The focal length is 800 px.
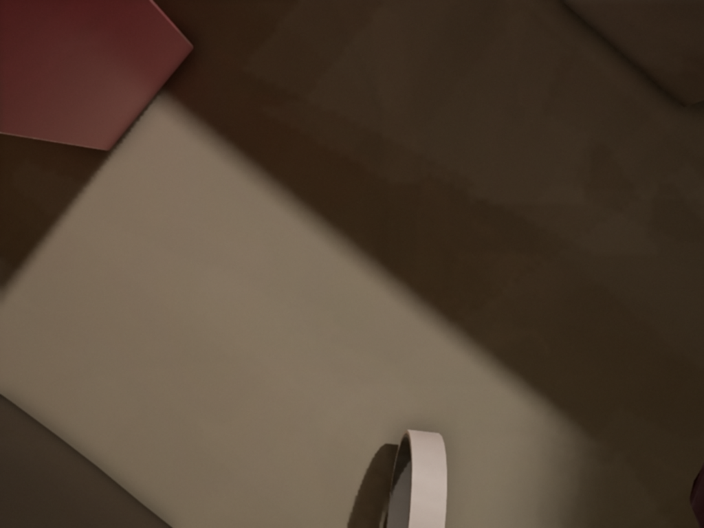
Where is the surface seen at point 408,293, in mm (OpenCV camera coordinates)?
(22, 12, 317)

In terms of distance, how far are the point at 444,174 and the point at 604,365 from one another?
0.332 ft

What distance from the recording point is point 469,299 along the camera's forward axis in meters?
0.318

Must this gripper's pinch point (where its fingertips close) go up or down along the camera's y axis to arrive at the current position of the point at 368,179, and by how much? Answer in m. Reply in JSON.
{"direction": "up", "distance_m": 0.055}

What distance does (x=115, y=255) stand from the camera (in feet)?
1.017

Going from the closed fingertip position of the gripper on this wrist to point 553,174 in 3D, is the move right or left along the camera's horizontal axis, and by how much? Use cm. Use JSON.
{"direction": "right", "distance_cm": 8.2}

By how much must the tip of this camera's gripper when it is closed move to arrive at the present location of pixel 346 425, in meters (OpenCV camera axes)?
(0.000, 0.042, 0.222)

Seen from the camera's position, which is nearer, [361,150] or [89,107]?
[89,107]

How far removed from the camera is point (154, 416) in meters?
0.317

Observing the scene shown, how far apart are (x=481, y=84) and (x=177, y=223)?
130mm

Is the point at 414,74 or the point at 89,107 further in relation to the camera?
the point at 414,74

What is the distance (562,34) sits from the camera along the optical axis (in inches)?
12.17

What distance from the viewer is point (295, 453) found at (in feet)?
1.053

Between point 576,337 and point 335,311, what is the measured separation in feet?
0.320

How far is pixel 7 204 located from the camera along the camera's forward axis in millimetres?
306

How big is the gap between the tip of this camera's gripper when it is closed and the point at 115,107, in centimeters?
20.4

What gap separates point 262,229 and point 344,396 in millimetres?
74

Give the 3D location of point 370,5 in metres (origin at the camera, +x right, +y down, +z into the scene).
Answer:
(0.007, -0.099, 0.305)

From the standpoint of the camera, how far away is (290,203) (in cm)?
31.1

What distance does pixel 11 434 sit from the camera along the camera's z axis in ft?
0.962

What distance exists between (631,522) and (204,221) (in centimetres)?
21.4

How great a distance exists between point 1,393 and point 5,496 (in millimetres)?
64

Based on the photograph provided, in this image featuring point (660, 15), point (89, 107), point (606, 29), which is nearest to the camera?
point (89, 107)

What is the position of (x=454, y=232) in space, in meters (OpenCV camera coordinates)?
(0.040, -0.013, 0.315)

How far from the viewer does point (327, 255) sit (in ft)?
1.029

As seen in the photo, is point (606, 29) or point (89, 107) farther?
point (606, 29)

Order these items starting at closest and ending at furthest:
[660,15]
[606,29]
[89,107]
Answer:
[89,107] < [660,15] < [606,29]
